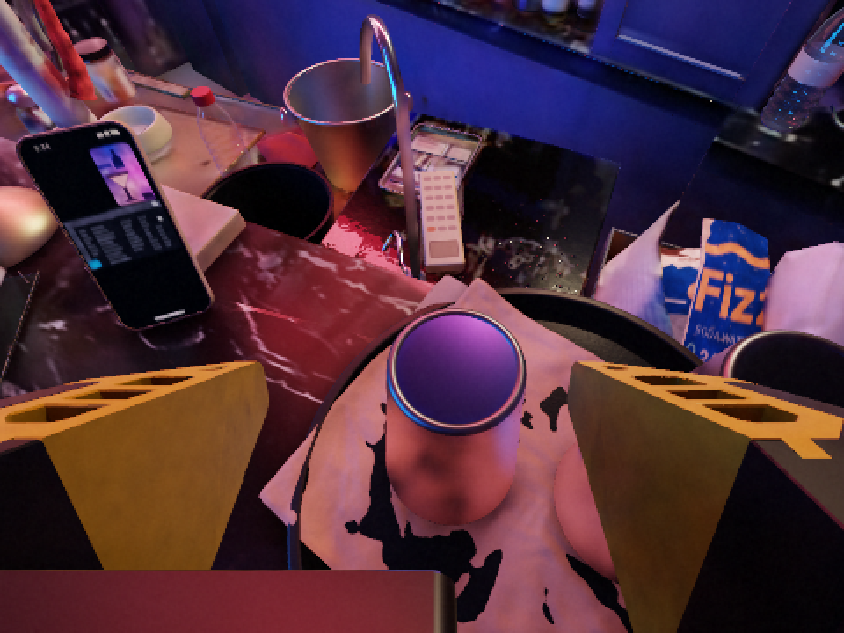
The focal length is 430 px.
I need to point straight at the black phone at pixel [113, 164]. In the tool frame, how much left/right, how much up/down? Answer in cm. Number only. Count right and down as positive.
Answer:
-22.4, -3.5
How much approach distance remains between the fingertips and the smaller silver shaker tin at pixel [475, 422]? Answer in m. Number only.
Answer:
0.038
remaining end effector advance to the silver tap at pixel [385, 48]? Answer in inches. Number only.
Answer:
9.0
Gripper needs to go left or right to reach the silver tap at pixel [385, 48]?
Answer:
left
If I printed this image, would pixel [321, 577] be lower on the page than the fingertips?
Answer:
yes
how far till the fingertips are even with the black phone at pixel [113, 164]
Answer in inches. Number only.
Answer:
8.9
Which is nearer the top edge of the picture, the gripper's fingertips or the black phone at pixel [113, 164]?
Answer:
the black phone at pixel [113, 164]
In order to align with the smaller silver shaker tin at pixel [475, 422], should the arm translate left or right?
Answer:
right
